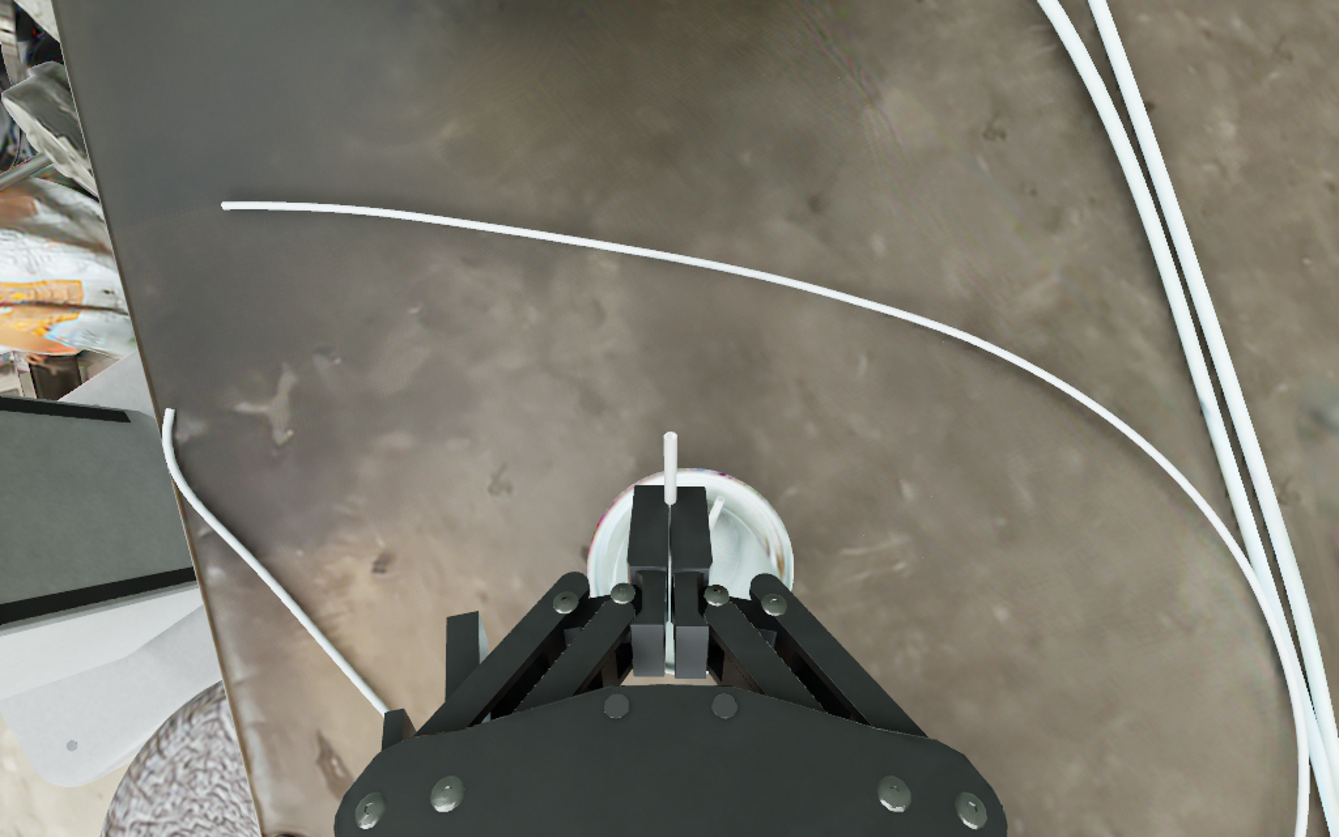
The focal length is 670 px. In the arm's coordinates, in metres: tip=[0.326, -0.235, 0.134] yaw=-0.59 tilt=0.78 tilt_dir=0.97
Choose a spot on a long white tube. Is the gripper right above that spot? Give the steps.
Long white tube: pixel (1186, 262)
Spot straight below the gripper: (667, 495)
Offset right in the image ≈ 0.175 m
Offset up in the image ≈ 0.077 m
Image right, in the arm's axes = (cos(yaw), sin(yaw)) = (cos(-0.59), sin(-0.59)) = (0.831, -0.556)
Image up, in the arm's axes = (-sin(yaw), cos(yaw)) = (0.556, 0.831)
Move = offset right × image right + offset up × image up = 0.175 × (0.831, -0.556) + 0.077 × (0.556, 0.831) = (0.188, -0.033) m
Goal = tip + move = (0.326, -0.235) + (0.188, -0.033) = (0.514, -0.268) m
Length of the move = √(0.188² + (-0.033)²) = 0.191 m
Lined up (within 0.02 m)? 0.191 ≥ 0.02, so no
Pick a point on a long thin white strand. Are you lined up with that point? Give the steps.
Long thin white strand: pixel (1003, 353)
Spot straight below the gripper: (667, 495)
Offset right in the image ≈ 0.111 m
Offset up in the image ≈ 0.045 m
Image right, in the arm's axes = (cos(yaw), sin(yaw)) = (cos(-0.59), sin(-0.59)) = (0.831, -0.556)
Image up, in the arm's axes = (-sin(yaw), cos(yaw)) = (0.556, 0.831)
Move = offset right × image right + offset up × image up = 0.111 × (0.831, -0.556) + 0.045 × (0.556, 0.831) = (0.117, -0.024) m
Goal = tip + move = (0.326, -0.235) + (0.117, -0.024) = (0.443, -0.259) m
Length of the move = √(0.117² + (-0.024)²) = 0.119 m
Lined up (within 0.02 m)? 0.119 ≥ 0.02, so no
